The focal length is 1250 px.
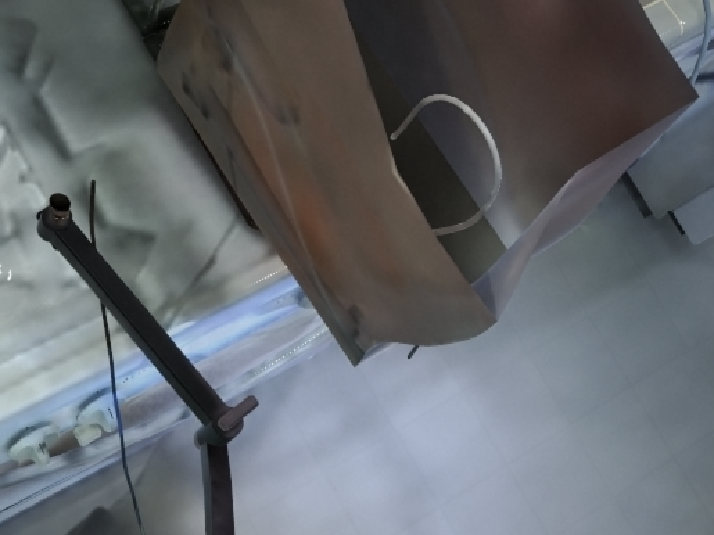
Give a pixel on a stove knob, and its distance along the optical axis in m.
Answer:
[38,446], 1.149 m

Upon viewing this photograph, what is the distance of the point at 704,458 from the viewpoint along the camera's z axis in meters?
2.371

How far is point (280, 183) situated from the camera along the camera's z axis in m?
1.104

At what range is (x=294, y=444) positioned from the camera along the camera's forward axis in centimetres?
213.2

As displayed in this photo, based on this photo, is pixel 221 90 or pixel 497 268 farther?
pixel 221 90

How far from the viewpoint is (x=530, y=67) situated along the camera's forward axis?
1094mm

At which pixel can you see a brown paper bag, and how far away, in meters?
[412,65], 1.248 meters

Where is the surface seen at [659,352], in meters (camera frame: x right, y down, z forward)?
(0.574, 0.162, 2.405)

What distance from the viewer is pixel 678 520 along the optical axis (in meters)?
2.316

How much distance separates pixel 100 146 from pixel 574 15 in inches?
18.77

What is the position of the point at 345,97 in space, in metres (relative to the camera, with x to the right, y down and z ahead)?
(-0.008, -0.124, 0.924)

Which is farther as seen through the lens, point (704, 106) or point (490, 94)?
point (704, 106)

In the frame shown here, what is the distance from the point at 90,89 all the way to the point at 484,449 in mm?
1227

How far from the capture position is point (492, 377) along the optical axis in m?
2.283

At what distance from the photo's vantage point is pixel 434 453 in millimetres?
2206

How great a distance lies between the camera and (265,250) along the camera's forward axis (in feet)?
4.035

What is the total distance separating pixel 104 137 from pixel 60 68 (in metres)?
0.083

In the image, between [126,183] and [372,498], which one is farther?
[372,498]

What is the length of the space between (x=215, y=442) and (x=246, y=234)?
270 millimetres
